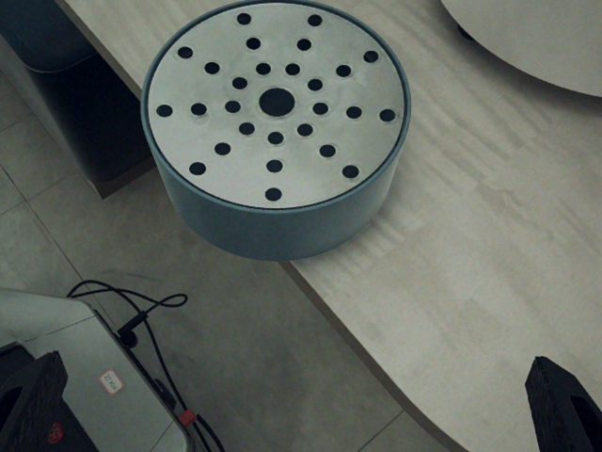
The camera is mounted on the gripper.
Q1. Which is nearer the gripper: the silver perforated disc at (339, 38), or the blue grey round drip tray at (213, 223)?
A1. blue grey round drip tray

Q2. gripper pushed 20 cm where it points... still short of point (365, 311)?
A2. no

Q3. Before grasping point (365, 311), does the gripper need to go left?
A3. no

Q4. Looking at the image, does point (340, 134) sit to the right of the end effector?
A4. yes

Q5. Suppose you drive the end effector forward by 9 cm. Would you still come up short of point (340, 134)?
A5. yes

